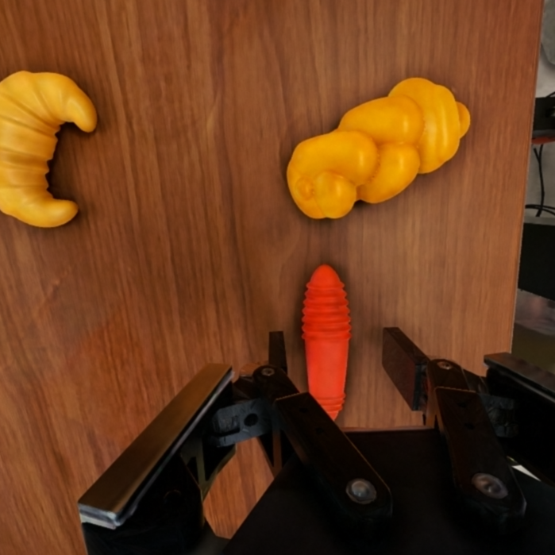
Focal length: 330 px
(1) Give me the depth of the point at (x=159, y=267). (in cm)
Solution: about 16.4 centimeters
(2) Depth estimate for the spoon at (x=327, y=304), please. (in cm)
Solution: about 15.7 centimeters
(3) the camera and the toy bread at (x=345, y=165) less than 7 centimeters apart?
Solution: nope
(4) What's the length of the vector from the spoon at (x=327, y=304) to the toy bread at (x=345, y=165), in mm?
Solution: about 63 millimeters
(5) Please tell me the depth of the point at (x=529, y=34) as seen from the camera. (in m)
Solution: about 0.143 meters
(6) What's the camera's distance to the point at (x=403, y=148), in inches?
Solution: about 5.1 inches
